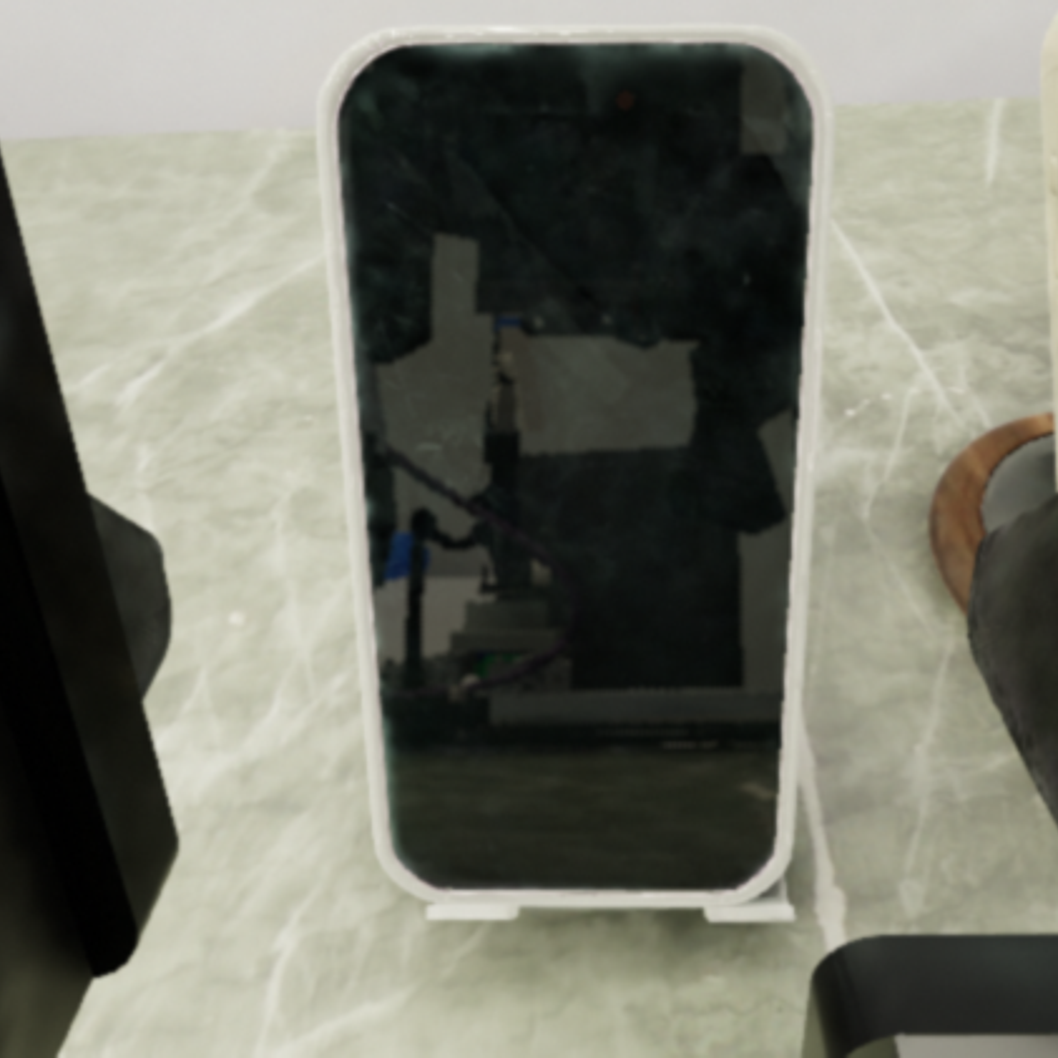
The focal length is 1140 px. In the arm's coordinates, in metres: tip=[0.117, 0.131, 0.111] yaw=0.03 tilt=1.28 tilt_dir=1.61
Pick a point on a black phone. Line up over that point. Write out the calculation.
Black phone: pixel (634, 307)
Going straight down, the gripper lands at: (604, 1005)
Error right in the picture ≈ 0.008 m
Error up in the picture ≈ 0.060 m
Picture right, in the arm's axes = (cos(yaw), sin(yaw)) = (cos(0.03), sin(0.03)) = (1.000, 0.030)
Picture up, in the arm's axes = (-sin(yaw), cos(yaw)) = (-0.030, 1.000)
Move = error right × picture right + error up × picture up = 0.008 × (1.000, 0.030) + 0.060 × (-0.030, 1.000) = (0.006, 0.060) m
Goal = tip + move = (0.117, 0.131) + (0.006, 0.060) = (0.123, 0.191) m
Length of the move = √(0.006² + 0.060²) = 0.060 m
Lined up already (within 0.02 m)? 0.060 ≥ 0.02, so no
